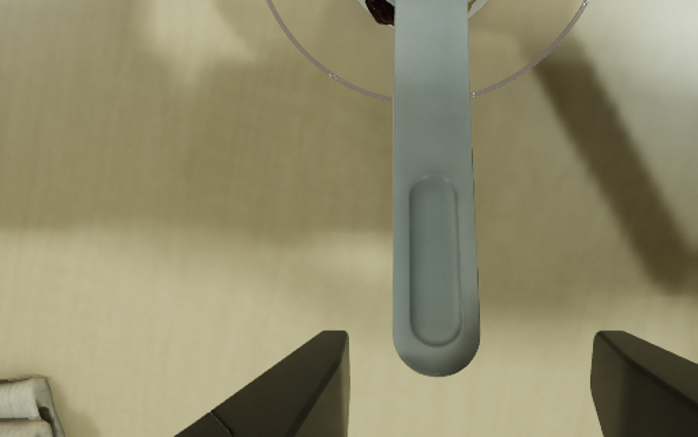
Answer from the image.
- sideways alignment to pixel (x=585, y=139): 2.2 inches to the right
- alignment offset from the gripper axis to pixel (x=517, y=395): 1.6 inches to the right, 3.8 inches down
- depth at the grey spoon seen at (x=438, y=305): 6.0 inches
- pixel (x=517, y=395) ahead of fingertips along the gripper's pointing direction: 5.8 inches
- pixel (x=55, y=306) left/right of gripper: Left
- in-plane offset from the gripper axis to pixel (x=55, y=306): 5.8 inches to the left, 2.6 inches down
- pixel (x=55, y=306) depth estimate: 11.2 inches
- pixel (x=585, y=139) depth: 9.7 inches
